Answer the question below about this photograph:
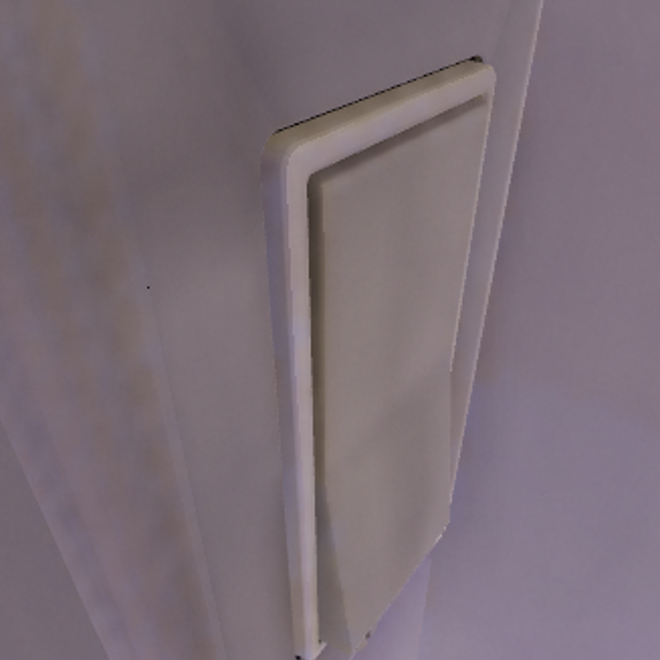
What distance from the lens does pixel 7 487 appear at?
48 millimetres

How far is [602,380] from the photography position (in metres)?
0.11

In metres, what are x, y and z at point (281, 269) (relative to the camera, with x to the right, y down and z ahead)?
(-0.003, -0.003, 0.052)

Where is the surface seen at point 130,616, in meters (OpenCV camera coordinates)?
(-0.017, 0.025, 0.055)

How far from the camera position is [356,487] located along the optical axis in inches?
2.80

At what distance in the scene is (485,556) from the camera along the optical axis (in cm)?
14.1

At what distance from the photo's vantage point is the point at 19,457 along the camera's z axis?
0.05m

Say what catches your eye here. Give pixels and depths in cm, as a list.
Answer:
- light switch (402, 210): 6.1 cm

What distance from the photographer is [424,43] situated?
0.06m

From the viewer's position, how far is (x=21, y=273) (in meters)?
0.04

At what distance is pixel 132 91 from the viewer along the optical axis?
1.52 inches

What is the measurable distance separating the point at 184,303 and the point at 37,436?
0.01 metres
